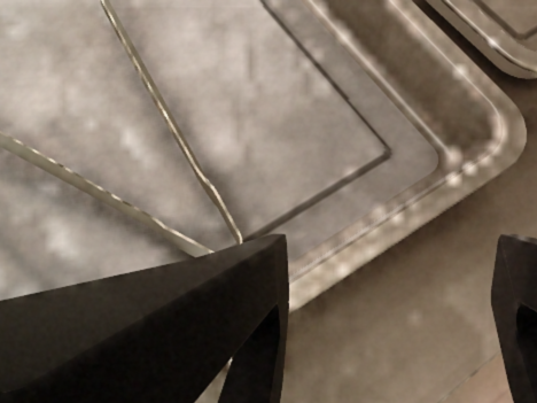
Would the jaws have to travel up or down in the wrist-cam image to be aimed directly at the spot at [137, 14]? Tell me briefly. I'd say up.
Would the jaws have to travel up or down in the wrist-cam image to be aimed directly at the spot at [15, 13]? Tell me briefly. I'd say up.
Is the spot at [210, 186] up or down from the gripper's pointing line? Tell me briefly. The gripper should go down.
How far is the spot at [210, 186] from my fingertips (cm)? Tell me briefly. approx 18.2 centimetres
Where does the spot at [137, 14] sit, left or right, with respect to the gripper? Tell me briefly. I'm going with left.
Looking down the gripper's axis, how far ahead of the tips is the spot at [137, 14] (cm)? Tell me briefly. 27.4 centimetres from the fingertips.
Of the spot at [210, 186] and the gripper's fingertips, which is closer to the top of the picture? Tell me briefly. The spot at [210, 186] is closer to the top edge than the gripper's fingertips.
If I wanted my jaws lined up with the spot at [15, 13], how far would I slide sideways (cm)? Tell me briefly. Should be 20.9 centimetres to the left.
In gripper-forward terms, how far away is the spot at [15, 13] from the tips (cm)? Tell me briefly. 26.9 centimetres from the fingertips.
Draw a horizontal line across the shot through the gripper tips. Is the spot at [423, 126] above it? Yes.
